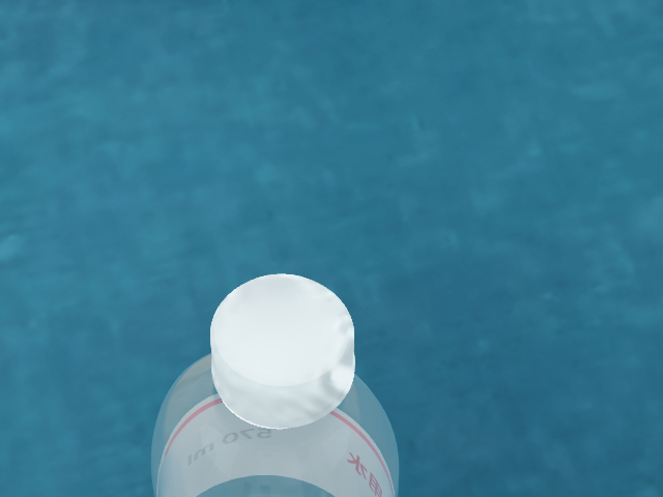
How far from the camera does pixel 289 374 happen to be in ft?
0.927

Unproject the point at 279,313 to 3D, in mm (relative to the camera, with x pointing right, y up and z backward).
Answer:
(-11, -14, -292)

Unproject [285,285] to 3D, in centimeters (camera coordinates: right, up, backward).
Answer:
(-1.0, -0.8, -29.7)

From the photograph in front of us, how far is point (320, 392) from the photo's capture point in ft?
0.939

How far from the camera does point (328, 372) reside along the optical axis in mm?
284

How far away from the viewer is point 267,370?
283 millimetres

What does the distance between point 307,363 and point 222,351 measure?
18mm

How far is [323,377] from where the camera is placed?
11.15 inches

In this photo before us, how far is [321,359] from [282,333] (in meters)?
0.011

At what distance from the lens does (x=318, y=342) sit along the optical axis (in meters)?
0.288

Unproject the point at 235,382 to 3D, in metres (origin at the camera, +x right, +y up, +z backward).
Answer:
(-0.020, -0.028, -0.284)

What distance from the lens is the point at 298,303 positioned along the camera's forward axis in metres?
0.294

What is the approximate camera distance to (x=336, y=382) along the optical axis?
0.946ft

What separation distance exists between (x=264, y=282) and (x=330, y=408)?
0.031 meters

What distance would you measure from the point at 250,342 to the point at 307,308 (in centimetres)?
1.5

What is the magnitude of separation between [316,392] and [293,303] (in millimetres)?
21

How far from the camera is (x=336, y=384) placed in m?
0.289
